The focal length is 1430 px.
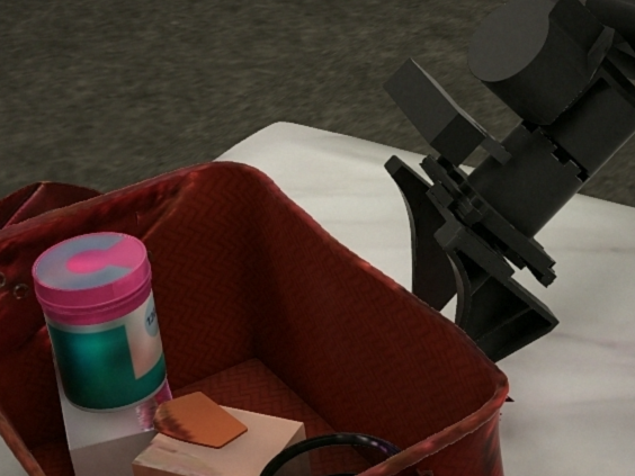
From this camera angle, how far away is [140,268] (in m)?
0.88

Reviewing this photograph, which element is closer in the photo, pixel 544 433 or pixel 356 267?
pixel 356 267

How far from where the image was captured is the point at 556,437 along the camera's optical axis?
973 millimetres

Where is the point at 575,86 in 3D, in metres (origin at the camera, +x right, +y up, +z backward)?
(0.153, 0.090, -0.842)

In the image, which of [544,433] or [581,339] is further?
[581,339]

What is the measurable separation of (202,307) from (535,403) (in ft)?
0.82

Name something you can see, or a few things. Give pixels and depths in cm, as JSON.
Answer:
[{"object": "teal jar", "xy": [116, 346], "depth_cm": 88.8}]

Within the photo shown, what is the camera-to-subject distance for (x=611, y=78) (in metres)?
0.86

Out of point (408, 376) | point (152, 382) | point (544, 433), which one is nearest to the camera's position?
point (408, 376)

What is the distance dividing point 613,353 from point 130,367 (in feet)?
1.21

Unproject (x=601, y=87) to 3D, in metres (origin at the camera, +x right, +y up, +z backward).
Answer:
(0.173, 0.092, -0.866)

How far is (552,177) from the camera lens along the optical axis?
0.88 m

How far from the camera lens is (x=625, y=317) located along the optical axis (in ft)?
3.58

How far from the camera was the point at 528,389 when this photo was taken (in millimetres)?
1024

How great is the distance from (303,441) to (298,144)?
639mm

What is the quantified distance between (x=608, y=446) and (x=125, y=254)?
1.136 feet

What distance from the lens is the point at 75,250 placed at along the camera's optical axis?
0.91 metres

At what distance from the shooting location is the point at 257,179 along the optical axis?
3.232ft
